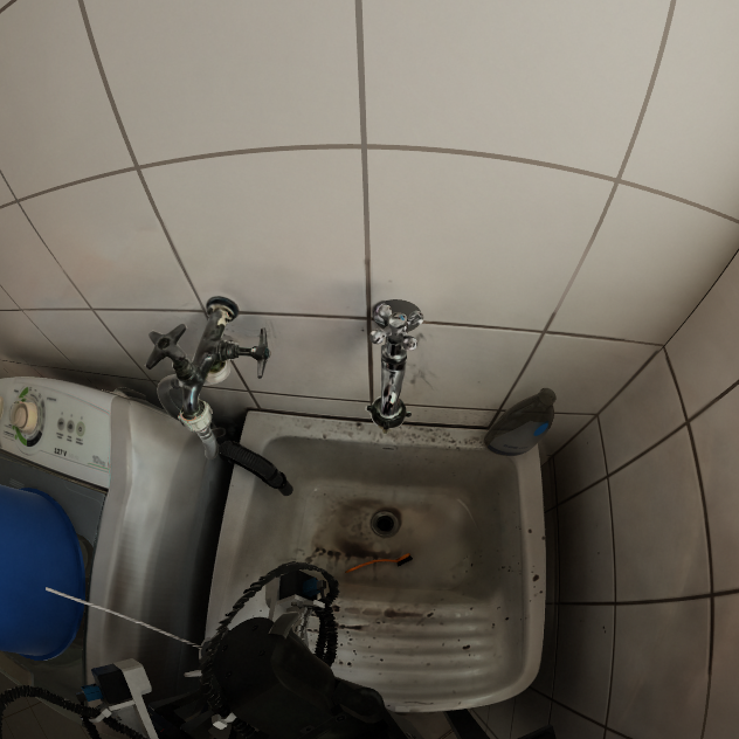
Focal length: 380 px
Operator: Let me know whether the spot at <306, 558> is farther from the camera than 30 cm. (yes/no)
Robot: Yes
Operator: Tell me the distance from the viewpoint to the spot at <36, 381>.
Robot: ~50.8 cm
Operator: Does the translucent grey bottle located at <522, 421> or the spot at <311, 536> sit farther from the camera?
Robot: The spot at <311, 536>
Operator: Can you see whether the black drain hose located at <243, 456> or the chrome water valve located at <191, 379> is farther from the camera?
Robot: The black drain hose
